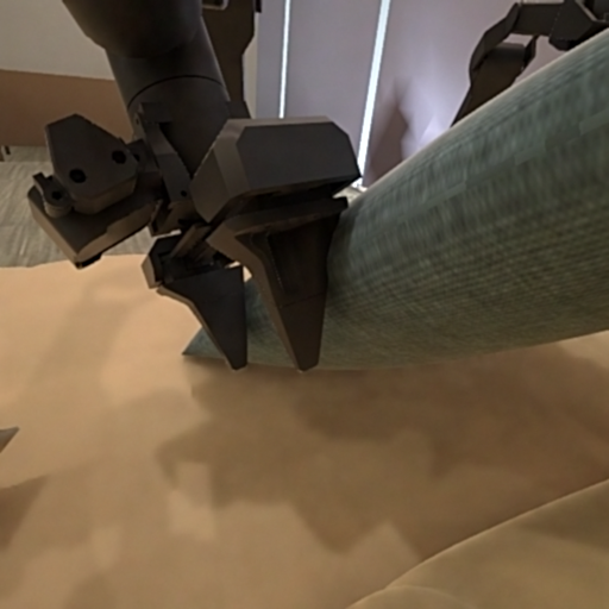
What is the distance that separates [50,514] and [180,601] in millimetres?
99

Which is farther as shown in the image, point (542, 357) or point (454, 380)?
point (542, 357)

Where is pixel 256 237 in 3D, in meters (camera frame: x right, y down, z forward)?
(-0.020, -0.027, 0.157)

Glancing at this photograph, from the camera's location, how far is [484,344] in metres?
0.17

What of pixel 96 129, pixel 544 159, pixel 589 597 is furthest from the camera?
pixel 96 129

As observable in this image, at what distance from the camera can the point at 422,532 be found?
0.25 m

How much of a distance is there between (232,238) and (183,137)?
7.8 centimetres

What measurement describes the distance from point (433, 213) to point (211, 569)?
222 mm

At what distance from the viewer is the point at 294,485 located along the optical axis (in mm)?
265

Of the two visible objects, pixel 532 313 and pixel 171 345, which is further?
pixel 171 345

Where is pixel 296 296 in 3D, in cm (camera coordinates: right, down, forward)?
(-0.3, -0.3, 17.3)

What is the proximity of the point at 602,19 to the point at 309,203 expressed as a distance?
1.439 ft

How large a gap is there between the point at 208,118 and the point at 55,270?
0.45 metres

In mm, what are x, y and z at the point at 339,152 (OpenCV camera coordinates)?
(14, -59, 150)

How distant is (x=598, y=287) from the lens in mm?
97

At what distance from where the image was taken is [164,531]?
230 mm

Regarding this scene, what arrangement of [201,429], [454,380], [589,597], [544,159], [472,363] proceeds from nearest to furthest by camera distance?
[544,159], [589,597], [201,429], [454,380], [472,363]

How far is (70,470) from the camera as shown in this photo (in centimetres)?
26.2

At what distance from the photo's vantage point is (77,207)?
0.521ft

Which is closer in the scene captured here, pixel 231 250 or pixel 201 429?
pixel 231 250

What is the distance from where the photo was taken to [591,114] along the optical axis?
0.07 m

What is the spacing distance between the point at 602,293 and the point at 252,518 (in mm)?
227

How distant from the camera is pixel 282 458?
28.4 cm
